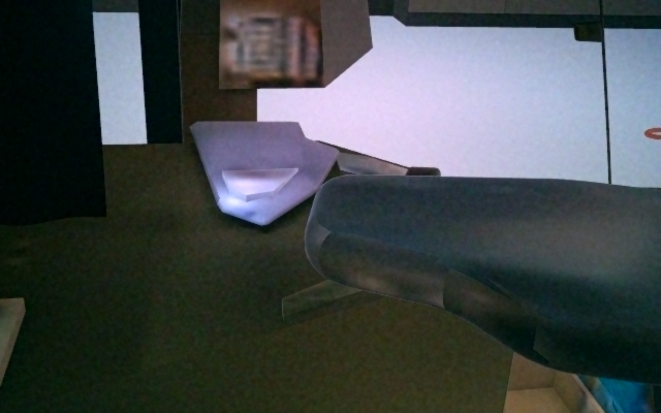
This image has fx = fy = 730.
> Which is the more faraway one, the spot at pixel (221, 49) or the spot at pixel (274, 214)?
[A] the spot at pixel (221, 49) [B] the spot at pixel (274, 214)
[A]
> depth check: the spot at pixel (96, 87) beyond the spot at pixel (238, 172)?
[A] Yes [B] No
[B]
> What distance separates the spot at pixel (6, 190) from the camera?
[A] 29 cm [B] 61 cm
[B]
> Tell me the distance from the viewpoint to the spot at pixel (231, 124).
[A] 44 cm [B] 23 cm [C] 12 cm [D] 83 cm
[D]
